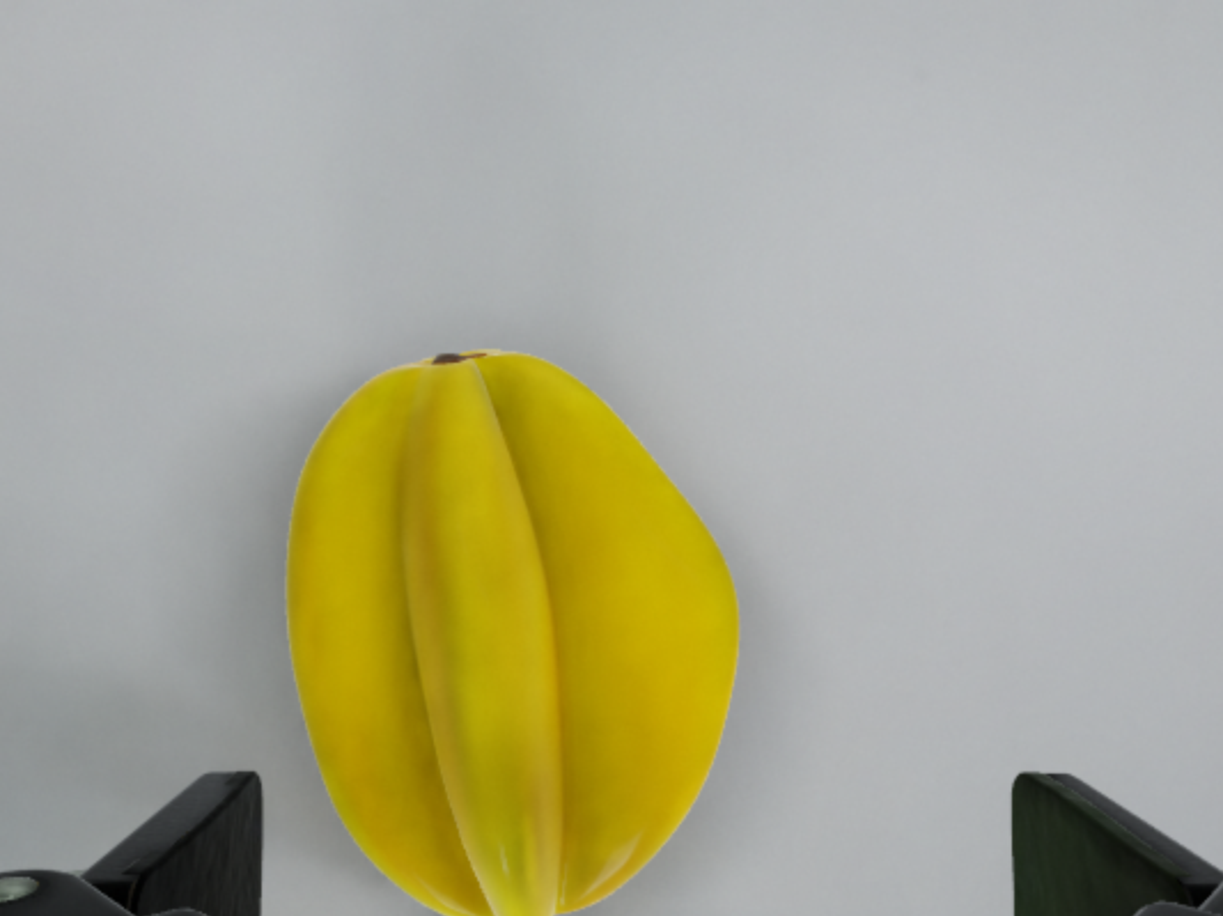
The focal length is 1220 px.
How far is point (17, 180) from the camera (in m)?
0.251
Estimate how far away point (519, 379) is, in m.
0.206
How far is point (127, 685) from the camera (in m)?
0.253
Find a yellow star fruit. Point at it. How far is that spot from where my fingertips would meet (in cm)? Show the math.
Where the fingertips would meet: pixel (632, 825), depth ~ 15.3 cm
Yellow star fruit: pixel (517, 722), depth ~ 18.9 cm
Forward = object depth - fingertip depth = 18.9 - 15.3 = 3.6 cm
Right of the fingertips ~ -1.7 cm
Down from the fingertips ~ -0.5 cm
Total distance = sqrt(forward**2 + right**2 + down**2) = sqrt(3.6**2 + (-1.7)**2 + (-0.5)**2) = 4.0 cm
